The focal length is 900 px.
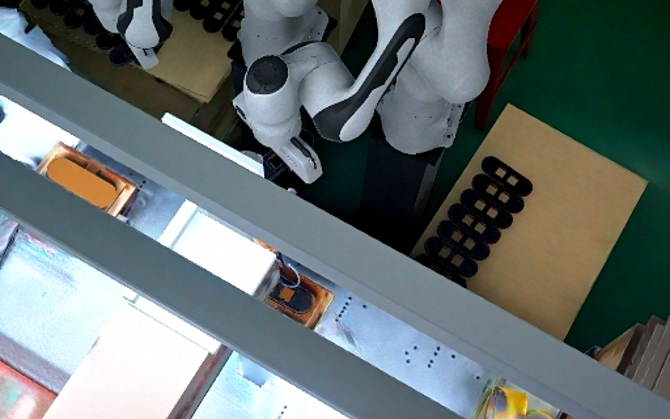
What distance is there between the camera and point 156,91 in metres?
2.210

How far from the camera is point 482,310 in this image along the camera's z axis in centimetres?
75.6

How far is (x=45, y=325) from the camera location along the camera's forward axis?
169.4 cm

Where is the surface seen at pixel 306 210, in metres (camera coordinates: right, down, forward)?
(-0.025, 0.001, 0.784)

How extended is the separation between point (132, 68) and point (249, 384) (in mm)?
926

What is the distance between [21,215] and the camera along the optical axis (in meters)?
0.879

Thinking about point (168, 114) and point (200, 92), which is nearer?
point (168, 114)

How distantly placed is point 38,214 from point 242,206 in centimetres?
23.1

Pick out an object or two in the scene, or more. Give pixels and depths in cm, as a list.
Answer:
- black oval panel (511, 206): 216.4 cm

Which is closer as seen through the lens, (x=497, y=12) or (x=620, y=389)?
(x=620, y=389)

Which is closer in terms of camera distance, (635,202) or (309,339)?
(309,339)

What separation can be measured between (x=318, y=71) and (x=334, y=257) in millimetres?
750

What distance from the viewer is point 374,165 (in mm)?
2085

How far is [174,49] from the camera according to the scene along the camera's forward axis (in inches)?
87.75

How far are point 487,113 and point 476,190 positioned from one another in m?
0.573

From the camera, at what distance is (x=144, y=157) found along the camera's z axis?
79.8cm

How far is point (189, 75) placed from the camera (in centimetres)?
220.3

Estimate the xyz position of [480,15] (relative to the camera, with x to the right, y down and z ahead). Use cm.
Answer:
(25.0, -33.3, 154.2)
